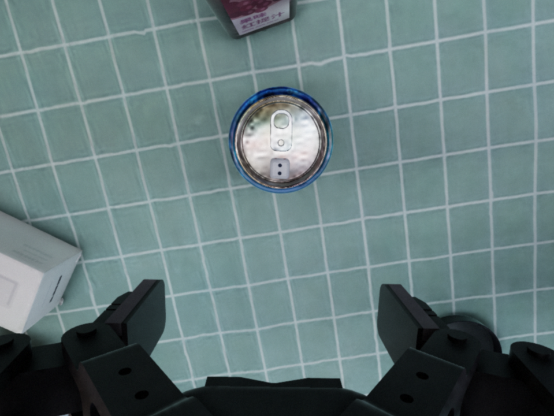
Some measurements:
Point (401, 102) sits 0.313 m from the camera.
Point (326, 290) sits 0.351 m from the camera.
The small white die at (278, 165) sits 0.206 m from the camera.
